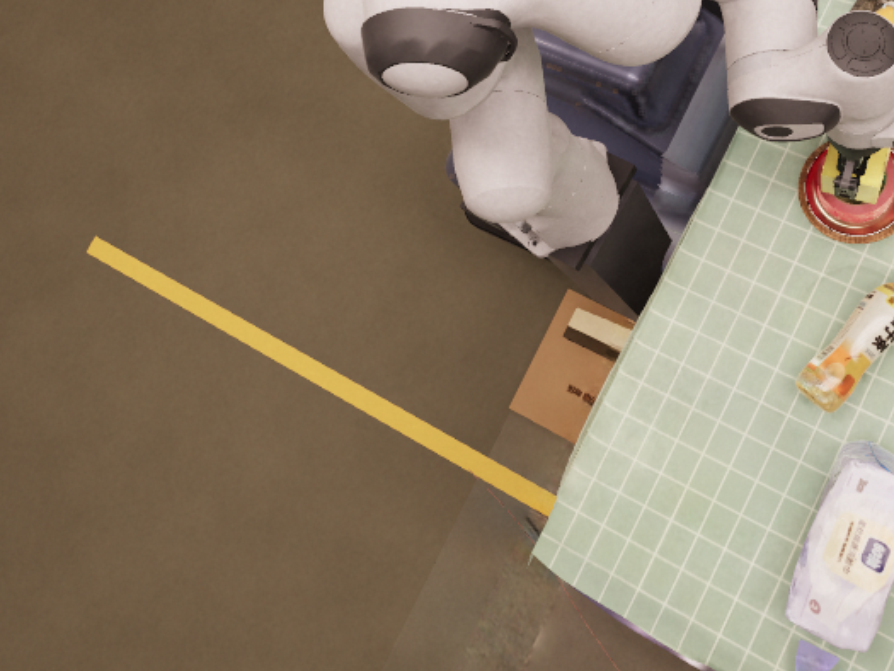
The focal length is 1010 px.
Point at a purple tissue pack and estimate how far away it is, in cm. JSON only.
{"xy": [853, 539], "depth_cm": 117.4}
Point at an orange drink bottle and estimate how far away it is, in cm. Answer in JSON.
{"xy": [867, 344], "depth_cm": 126.6}
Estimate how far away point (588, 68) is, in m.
1.492
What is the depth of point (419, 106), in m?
0.982
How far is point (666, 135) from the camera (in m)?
1.631
